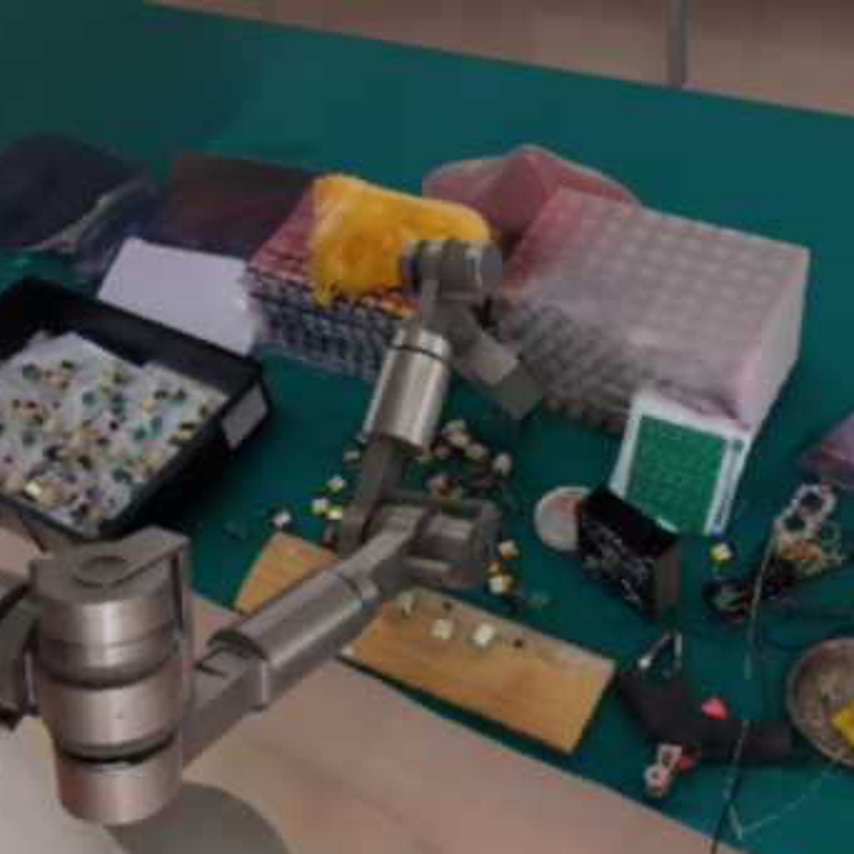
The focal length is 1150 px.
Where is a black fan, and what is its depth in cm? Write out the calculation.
Location: (638, 543)
Opposite edges: (574, 515), (678, 588)
Apparent size = sqrt((678 - 574)^2 + (588 - 515)^2) = 127 px
True size: about 14.2 cm
Distance from the camera = focal length * true size / apparent size = 1150 * 14.2 / 127 = 128.6 cm
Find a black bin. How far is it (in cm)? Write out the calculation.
Location: (43, 300)
Opposite edges: (4, 529), (121, 307)
Apparent size = sqrt((121 - 4)^2 + (529 - 307)^2) = 251 px
True size: about 35.6 cm
Distance from the camera = focal length * true size / apparent size = 1150 * 35.6 / 251 = 163.1 cm
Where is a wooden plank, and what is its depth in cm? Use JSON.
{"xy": [505, 682], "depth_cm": 126.6}
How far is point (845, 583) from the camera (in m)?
1.302
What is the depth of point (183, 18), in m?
2.446
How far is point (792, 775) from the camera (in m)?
1.161
